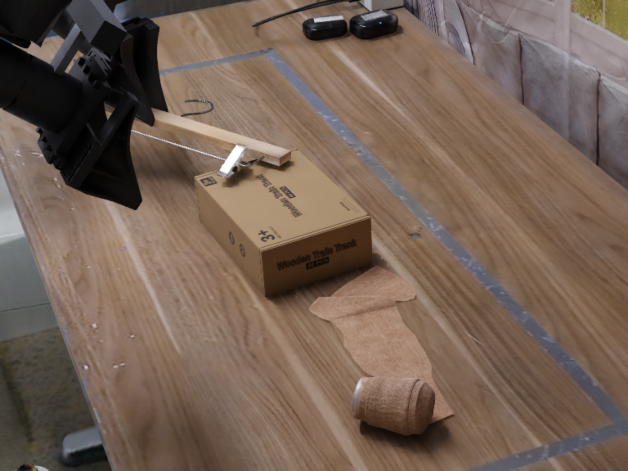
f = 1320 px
how far away is the tan wrap at (372, 307) from pixel (388, 65)
(A) 36 cm
(B) 122 cm
(C) 66 cm
(D) 19 cm
(C)
What's the depth of the tan wrap at (372, 307) in this frame?
(A) 149 cm
(B) 501 cm
(C) 273 cm
(A)
Please tell me the depth of the cardboard box at (284, 250) as seen from the camera.
(A) 150 cm
(B) 244 cm
(A)
If you measured straight from the cardboard box at (284, 250) to the wooden hanger at (238, 150) with a ruler, what would you get?
(A) 18 cm
(B) 73 cm
(C) 37 cm
(A)
Tell me how far it is between pixel (418, 126) and pixel (213, 34).
(A) 101 cm
(B) 48 cm
(C) 70 cm
(B)
what is the distance from camera to pixel (48, 432) minus the distance to the wooden hanger at (238, 150)
(A) 150 cm
(B) 105 cm
(C) 74 cm
(B)
